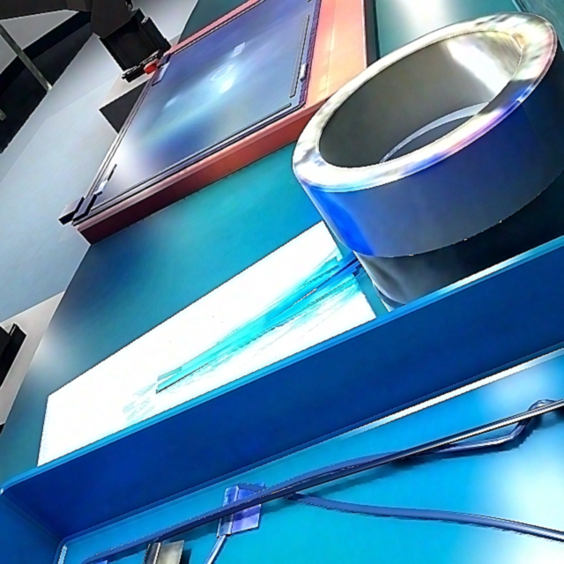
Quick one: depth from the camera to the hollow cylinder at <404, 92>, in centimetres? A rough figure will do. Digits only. 33
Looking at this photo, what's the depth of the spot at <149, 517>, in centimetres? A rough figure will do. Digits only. 33
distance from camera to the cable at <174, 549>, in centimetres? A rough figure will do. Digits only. 30
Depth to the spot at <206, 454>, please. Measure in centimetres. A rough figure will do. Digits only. 31
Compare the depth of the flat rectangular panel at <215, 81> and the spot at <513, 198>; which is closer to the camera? spot at <513, 198>
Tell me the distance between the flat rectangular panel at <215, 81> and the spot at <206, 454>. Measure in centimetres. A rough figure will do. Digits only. 48
